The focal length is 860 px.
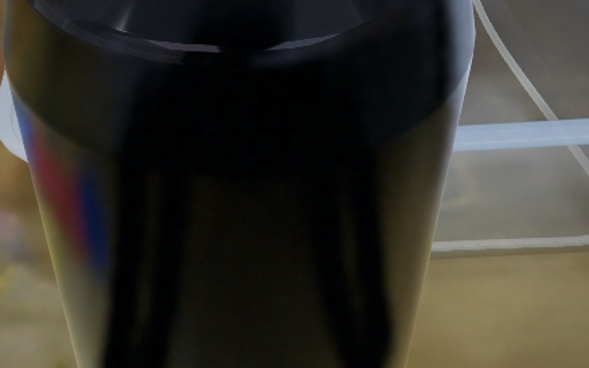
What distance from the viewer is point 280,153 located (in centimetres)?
5.4

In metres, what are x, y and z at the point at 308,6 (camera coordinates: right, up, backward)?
(0.001, 0.011, -0.051)

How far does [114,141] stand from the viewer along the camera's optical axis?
0.055 meters

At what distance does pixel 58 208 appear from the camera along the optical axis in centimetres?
6.5

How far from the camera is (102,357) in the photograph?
0.077 m

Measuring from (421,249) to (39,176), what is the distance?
0.032m

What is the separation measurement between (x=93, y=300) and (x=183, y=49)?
2.8 centimetres

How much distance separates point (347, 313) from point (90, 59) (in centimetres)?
3.0

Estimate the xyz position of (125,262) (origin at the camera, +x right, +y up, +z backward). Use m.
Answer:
(-0.012, -0.006, -0.063)

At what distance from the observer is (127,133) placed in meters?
0.054

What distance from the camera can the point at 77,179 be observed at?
0.059 metres

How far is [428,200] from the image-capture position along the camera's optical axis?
6.9cm

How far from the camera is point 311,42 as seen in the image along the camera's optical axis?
0.169 feet

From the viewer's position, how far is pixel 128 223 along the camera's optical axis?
2.36 inches

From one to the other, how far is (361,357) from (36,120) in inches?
1.39

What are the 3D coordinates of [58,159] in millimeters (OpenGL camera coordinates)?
(-17, 2, -60)
